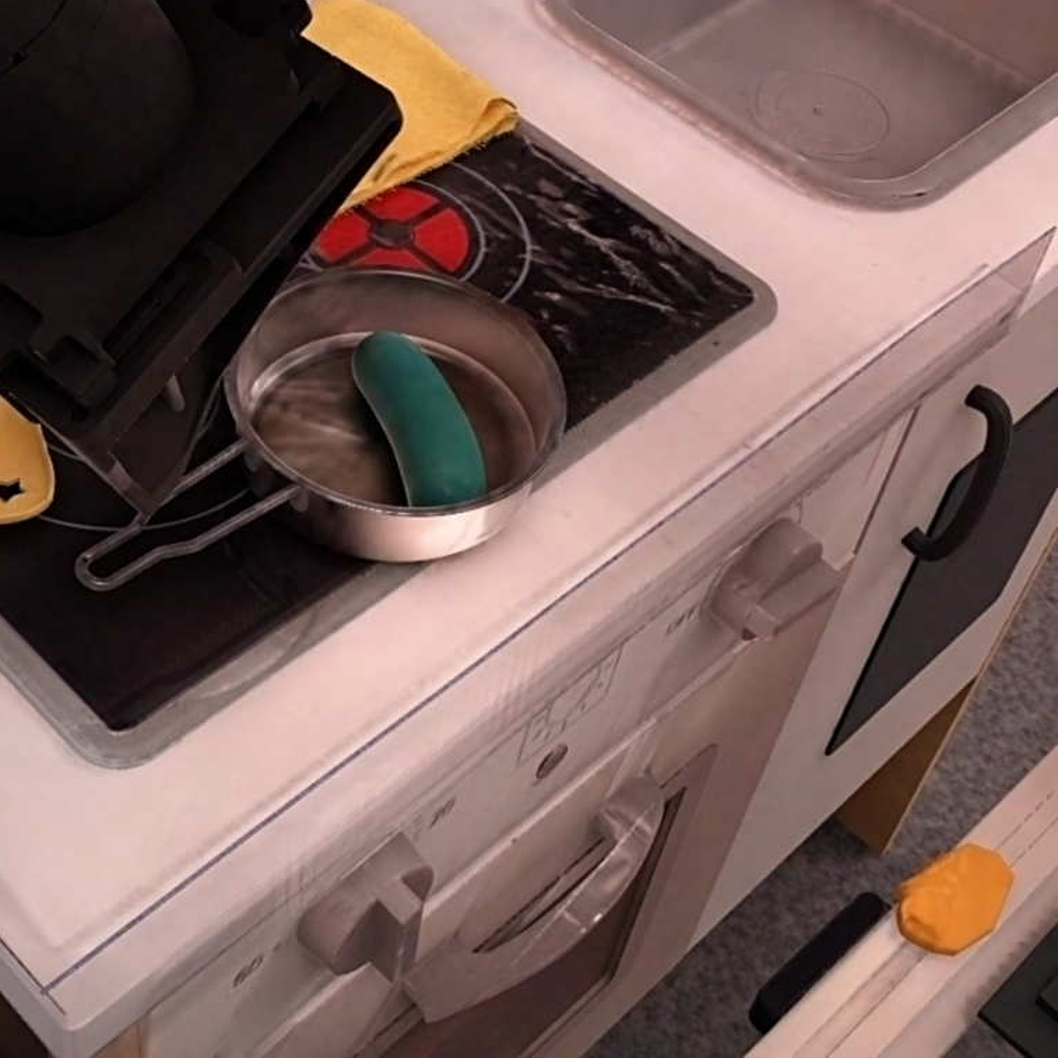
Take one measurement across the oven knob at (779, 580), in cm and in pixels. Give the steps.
Actual span ≈ 4.1 cm
Opposite edges: (730, 630), (819, 540)
Span in pixels = sqrt((819 - 730)^2 + (630 - 540)^2) = 127 px
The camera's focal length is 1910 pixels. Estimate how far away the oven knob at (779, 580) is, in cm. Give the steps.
Depth = focal length * actual span / span in pixels = 1910 * 4.1 / 127 = 61.7 cm
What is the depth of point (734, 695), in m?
0.70
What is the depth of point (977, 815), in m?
1.25
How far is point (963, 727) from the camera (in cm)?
129.9
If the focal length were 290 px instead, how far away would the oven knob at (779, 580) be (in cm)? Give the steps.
Depth = focal length * actual span / span in pixels = 290 * 4.1 / 127 = 9.4 cm
